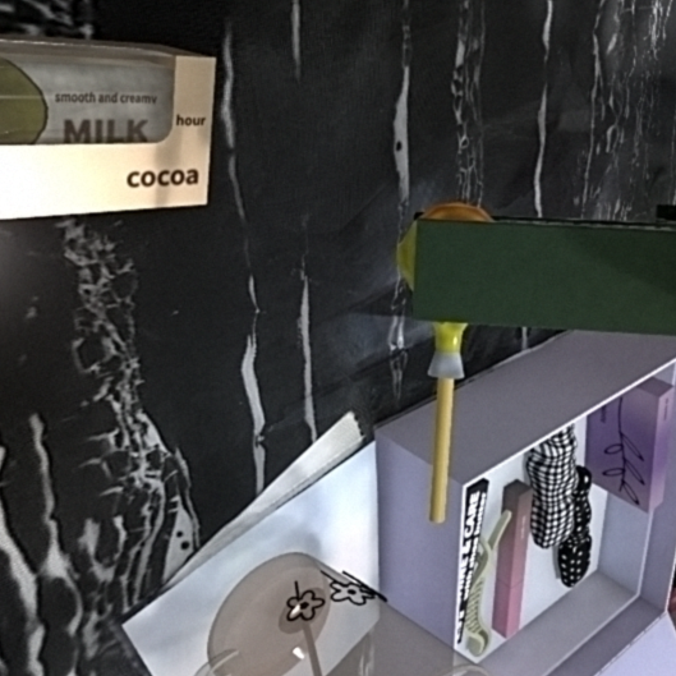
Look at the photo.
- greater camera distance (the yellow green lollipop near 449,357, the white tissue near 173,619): The white tissue
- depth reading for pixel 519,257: 19.6 cm
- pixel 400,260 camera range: 21.6 cm
